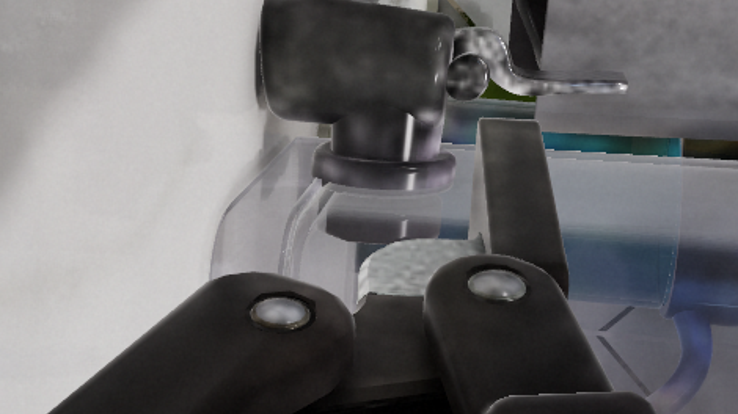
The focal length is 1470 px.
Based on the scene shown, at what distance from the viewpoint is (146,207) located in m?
0.262

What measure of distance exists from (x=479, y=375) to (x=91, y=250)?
130mm

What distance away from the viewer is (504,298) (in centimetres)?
12.2

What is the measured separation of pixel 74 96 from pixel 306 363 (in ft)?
0.367

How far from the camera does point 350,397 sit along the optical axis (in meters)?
0.119

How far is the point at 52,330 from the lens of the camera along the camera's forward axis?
0.217 metres

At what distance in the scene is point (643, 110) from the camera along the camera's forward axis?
0.390 m

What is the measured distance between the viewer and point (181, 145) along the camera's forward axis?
28.2 cm

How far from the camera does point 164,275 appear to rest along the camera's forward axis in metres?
0.279

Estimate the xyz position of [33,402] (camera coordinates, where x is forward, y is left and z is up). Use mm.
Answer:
(212, 48, -28)

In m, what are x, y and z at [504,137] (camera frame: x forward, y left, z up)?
(0.160, -0.015, 0.008)

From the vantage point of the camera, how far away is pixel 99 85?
8.94 inches

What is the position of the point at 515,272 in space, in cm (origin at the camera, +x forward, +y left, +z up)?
(12.7, -1.3, -0.6)

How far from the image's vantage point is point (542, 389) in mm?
111

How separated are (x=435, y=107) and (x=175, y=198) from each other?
0.083m
